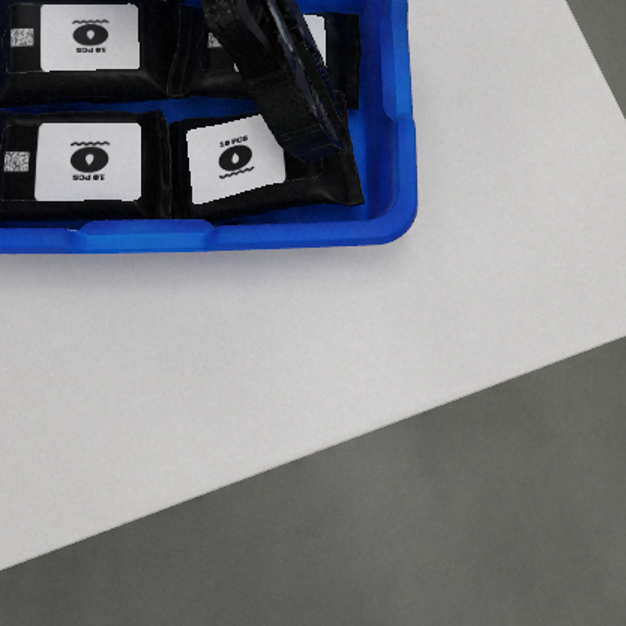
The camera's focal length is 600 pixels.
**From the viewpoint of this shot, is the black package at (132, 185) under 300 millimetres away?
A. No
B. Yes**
A

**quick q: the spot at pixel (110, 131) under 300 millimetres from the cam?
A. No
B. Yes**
A

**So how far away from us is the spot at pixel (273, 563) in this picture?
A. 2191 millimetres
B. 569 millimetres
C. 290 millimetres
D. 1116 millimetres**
D

